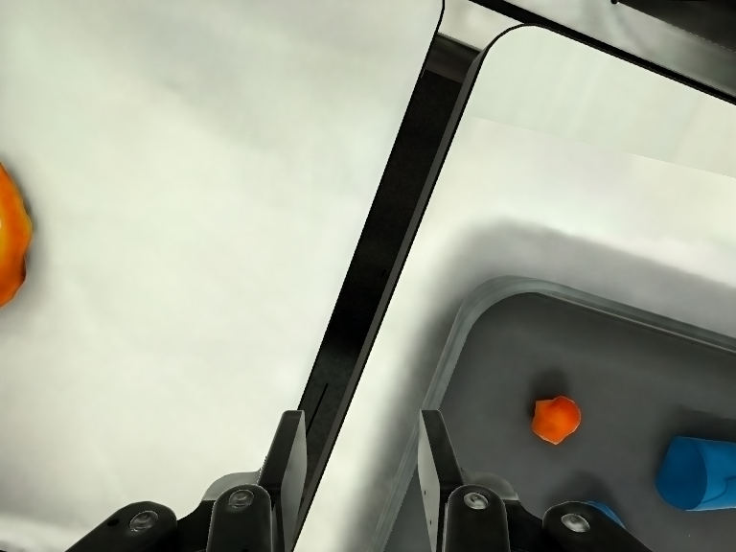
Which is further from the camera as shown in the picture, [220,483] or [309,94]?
[309,94]

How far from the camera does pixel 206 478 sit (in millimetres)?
240

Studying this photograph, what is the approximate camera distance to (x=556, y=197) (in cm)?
19.5

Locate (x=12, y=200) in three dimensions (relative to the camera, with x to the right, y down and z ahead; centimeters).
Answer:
(-15.2, -3.2, 19.8)

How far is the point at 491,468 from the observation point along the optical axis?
223mm

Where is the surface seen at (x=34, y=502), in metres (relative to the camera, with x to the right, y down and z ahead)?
(-0.176, 0.120, 0.244)

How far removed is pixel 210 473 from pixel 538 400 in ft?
0.554

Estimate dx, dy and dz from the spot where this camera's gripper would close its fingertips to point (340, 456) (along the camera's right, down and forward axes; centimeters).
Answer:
(-1.2, 3.9, 8.2)

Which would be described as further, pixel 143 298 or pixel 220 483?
pixel 143 298

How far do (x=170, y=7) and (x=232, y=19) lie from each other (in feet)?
0.083

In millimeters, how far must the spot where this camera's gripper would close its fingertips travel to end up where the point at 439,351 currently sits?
78

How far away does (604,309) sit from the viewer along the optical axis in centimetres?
18.0

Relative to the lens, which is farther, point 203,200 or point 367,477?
point 367,477

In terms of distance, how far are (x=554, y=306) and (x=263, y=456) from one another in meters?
0.161

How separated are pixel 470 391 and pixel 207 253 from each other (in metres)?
0.137

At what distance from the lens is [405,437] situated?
22.3 cm

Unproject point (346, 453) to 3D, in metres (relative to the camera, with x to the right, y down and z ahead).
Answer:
(-0.011, 0.087, 0.225)

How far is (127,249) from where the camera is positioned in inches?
8.30

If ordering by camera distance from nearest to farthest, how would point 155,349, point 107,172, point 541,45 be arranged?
1. point 541,45
2. point 107,172
3. point 155,349

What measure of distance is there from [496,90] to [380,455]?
0.173 m

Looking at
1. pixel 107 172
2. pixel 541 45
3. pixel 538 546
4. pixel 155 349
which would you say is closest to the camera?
pixel 538 546

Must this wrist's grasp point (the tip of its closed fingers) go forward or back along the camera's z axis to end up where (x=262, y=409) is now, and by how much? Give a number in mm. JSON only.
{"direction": "forward", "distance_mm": 86}

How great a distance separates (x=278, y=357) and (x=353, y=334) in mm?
733

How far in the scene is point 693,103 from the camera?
18.5 cm

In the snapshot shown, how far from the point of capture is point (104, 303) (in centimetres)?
21.7

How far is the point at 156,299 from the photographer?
21.6 centimetres

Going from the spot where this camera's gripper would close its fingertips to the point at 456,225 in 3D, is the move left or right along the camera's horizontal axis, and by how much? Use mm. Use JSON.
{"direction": "right", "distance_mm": 40}
